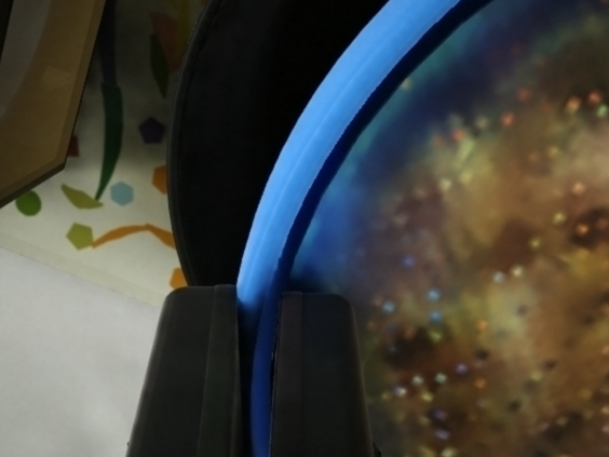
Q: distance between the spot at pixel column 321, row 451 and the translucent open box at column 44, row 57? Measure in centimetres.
About 16.2 cm, straight-line.

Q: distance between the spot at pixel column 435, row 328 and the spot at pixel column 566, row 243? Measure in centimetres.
About 1.4 cm, straight-line.

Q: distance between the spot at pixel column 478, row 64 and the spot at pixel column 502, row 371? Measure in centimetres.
About 2.8 cm, straight-line.

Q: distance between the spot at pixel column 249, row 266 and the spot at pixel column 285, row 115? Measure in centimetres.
About 15.1 cm, straight-line.

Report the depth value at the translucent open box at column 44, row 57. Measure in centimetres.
The translucent open box at column 44, row 57 sits about 18.8 cm away.

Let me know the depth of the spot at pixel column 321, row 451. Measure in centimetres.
Roughly 4.8 cm from the viewpoint.

